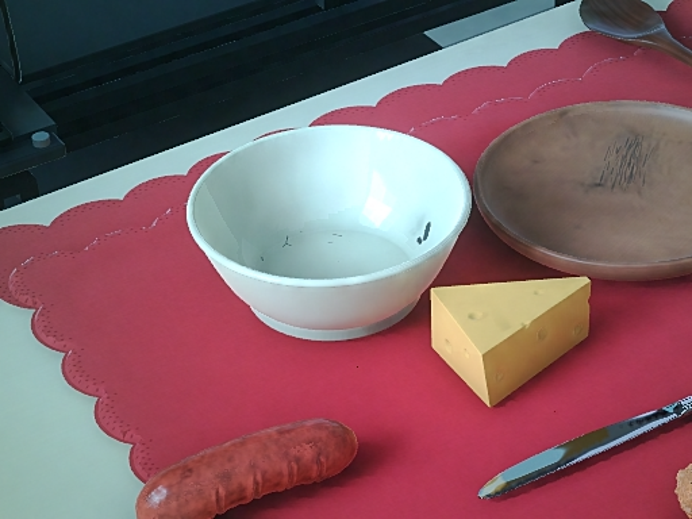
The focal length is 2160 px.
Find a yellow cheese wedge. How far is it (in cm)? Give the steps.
Position in the image: (539, 322)
Opposite edges: (434, 349), (586, 337)
Size in pixels = √((586 - 434)² + (349 - 337)²) = 152 px
Physical size ≈ 6.9 cm
Distance = focal length · physical size / size in pixels = 2160 · 6.9 / 152 = 98.1 cm
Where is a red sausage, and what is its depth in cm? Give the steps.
Position in the image: (187, 480)
Opposite edges: (135, 507), (355, 433)
Size in pixels = √((355 - 135)² + (507 - 433)²) = 232 px
Physical size ≈ 9.6 cm
Distance = focal length · physical size / size in pixels = 2160 · 9.6 / 232 = 89.4 cm
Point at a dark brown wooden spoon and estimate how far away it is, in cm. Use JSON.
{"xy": [644, 22], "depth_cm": 119.0}
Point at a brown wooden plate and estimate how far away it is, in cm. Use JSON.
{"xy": [576, 175], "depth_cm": 106.9}
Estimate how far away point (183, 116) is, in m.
1.579
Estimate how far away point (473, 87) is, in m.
1.162
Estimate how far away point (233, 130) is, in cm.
114.1
